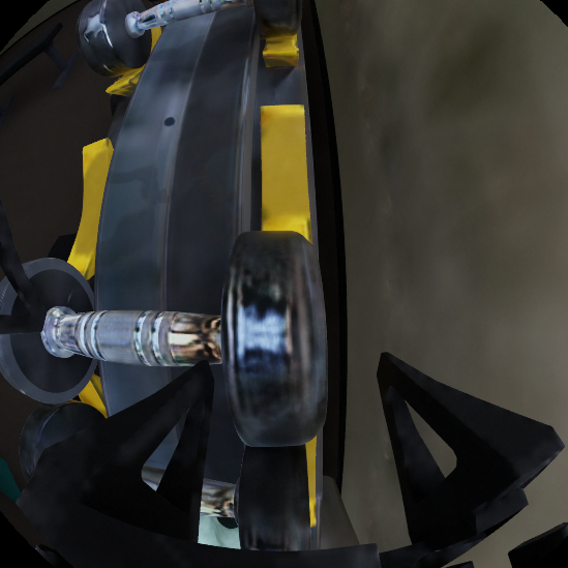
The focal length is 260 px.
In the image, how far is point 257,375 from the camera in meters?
0.077

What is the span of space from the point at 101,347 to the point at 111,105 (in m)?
0.675

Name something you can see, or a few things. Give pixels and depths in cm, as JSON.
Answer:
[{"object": "small dumbbell", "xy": [289, 362], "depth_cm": 7.7}, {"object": "dumbbell rack", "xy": [286, 185], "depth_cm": 20.1}]

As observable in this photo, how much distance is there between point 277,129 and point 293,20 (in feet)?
0.441

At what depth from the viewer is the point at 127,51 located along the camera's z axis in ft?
0.555

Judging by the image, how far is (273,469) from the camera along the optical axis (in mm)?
108

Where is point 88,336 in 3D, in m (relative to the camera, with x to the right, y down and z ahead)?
(-0.117, 0.032, 0.121)

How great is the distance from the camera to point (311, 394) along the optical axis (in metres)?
0.079

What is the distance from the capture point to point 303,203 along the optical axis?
0.647 feet

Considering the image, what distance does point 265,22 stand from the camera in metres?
0.159

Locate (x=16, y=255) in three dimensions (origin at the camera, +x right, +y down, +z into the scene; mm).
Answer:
(-140, -14, 81)

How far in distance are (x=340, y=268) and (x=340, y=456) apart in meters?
0.765

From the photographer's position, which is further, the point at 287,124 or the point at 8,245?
the point at 287,124

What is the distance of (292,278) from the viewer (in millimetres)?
86

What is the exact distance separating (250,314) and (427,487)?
0.090 metres

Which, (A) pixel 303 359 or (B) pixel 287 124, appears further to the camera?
(B) pixel 287 124

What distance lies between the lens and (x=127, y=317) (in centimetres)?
12.6

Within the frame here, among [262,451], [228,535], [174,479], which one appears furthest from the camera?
[228,535]
